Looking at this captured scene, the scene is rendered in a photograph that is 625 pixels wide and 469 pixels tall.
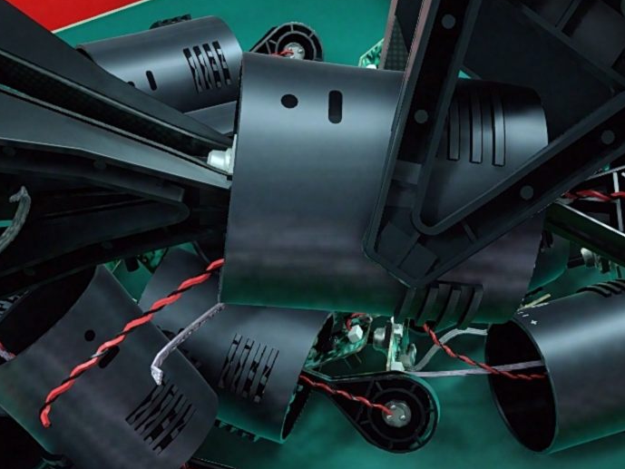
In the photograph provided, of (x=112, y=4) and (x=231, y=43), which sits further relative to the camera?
(x=112, y=4)

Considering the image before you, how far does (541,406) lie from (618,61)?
0.847 feet

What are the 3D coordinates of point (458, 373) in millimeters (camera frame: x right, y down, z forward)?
(56, 54, 447)

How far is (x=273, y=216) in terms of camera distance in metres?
0.233

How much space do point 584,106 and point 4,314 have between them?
21.5 centimetres

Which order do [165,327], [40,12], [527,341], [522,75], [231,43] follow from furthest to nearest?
1. [40,12]
2. [231,43]
3. [527,341]
4. [165,327]
5. [522,75]

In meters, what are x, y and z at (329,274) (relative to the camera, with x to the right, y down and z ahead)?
(0.004, 0.008, 0.241)

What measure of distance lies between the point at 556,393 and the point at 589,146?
199mm

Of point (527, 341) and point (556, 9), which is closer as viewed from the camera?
point (556, 9)

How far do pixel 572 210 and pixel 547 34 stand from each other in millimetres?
45

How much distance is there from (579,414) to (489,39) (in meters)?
0.180

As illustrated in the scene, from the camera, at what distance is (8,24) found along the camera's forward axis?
0.814 ft

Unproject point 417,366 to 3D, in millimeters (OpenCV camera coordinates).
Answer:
(42, 52, 461)

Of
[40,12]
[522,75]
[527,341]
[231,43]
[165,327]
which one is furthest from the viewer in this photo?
[40,12]

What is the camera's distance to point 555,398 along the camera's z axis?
41.8 cm

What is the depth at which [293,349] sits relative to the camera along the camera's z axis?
0.413 meters

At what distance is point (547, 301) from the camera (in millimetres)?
469

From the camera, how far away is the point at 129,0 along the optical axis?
1077 mm

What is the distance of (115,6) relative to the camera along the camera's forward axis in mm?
1062

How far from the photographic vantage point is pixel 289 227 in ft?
0.768

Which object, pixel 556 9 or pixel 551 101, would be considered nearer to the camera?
pixel 556 9

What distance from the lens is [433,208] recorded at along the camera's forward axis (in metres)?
0.235

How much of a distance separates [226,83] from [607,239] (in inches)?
11.05
